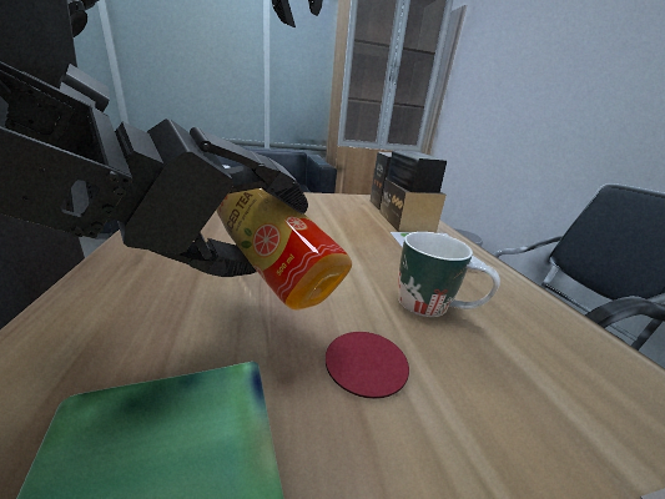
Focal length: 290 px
Which of these is closer to the viewer: the red round coaster at (x=349, y=366) or the green patterned mug at (x=434, y=287)? Use a full sentence.
Answer: Measured from the camera, the closer of the red round coaster at (x=349, y=366) and the green patterned mug at (x=434, y=287) is the red round coaster.
How far does the box at (x=408, y=205) lie from the point of view of this shot? Use a full sentence.
Answer: The distance between the camera and the box at (x=408, y=205) comes out to 67 centimetres.
Please report the distance between the lens and the yellow red drink bottle at (x=312, y=265). Use a full sentence.
Answer: The distance from the camera to the yellow red drink bottle at (x=312, y=265) is 25 centimetres.
distance camera the spot at pixel (x=433, y=260)
Use a full sentence.
Answer: The distance between the lens and the spot at pixel (x=433, y=260) is 36 centimetres.
What's the camera depth reading for the spot at pixel (x=323, y=245)? Use a full sentence.
Answer: From the lens, the spot at pixel (x=323, y=245) is about 26 centimetres away.
Does the camera see the spot at pixel (x=413, y=228) from a shorter distance than the spot at pixel (x=15, y=124)? Yes or no?
Answer: No
Which is closer: the spot at pixel (x=101, y=217), the spot at pixel (x=85, y=455)? Use a full sentence.
Answer: Of the two, the spot at pixel (x=101, y=217) and the spot at pixel (x=85, y=455), the one nearest the camera is the spot at pixel (x=101, y=217).
